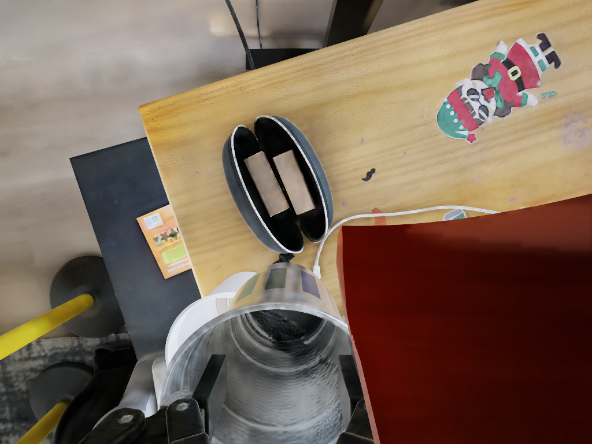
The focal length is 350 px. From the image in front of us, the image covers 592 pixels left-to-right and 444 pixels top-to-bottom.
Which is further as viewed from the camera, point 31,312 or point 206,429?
point 31,312

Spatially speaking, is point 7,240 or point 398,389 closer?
point 398,389

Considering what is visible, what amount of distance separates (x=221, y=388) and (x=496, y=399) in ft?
0.537

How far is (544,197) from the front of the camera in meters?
0.445

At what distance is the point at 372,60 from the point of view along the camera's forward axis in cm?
42.5

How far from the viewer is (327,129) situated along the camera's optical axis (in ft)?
1.423

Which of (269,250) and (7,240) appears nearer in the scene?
(269,250)

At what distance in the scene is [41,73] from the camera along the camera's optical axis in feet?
4.310

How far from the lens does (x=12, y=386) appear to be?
1449mm

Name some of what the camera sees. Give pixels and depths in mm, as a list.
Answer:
- wooden block [268,179]: 412 mm
- white charging cable [315,269]: 446 mm

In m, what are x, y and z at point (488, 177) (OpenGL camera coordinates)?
(0.246, 0.057, -0.442)

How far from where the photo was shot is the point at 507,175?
0.442 metres

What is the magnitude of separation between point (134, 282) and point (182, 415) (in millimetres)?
972

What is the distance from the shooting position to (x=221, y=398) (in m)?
0.161

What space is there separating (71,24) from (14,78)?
30.0cm

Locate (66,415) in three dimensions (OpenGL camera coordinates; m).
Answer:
(-0.763, -0.644, -1.151)

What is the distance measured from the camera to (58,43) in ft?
4.269

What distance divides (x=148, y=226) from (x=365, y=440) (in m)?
0.964
